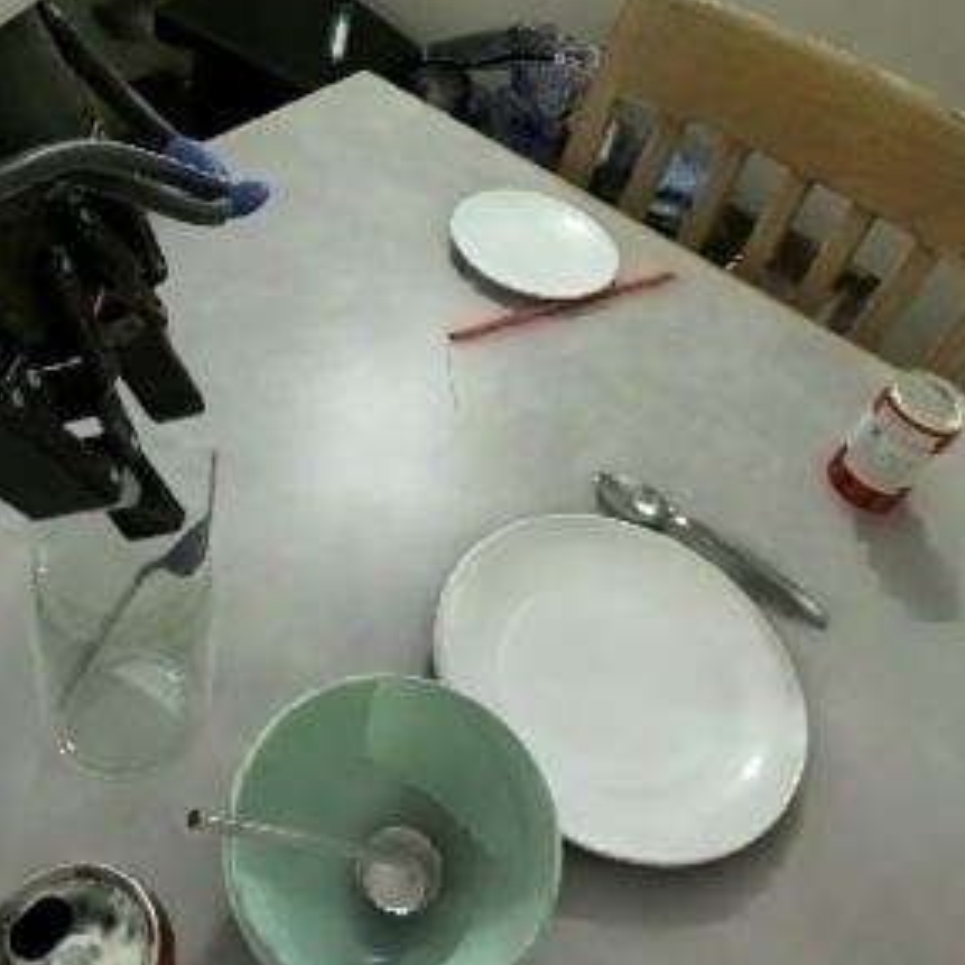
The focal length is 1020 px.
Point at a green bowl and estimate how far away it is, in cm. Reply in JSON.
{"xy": [348, 768], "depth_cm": 47.8}
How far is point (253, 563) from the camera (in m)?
0.568
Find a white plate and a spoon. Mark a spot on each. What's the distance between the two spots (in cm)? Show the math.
White plate: pixel (566, 616), depth ≈ 58.0 cm
Spoon: pixel (623, 489), depth ≈ 65.8 cm
Offset in the image plane ≈ 8.3 cm
Depth offset = 65.8 - 58.0 = 7.8 cm
Total distance = sqrt(offset in the image plane^2 + depth offset^2) = sqrt(8.3^2 + 7.8^2) = 11.4 cm
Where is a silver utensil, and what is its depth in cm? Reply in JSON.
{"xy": [384, 882], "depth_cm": 45.9}
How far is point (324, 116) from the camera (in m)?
0.901
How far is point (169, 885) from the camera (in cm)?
44.6
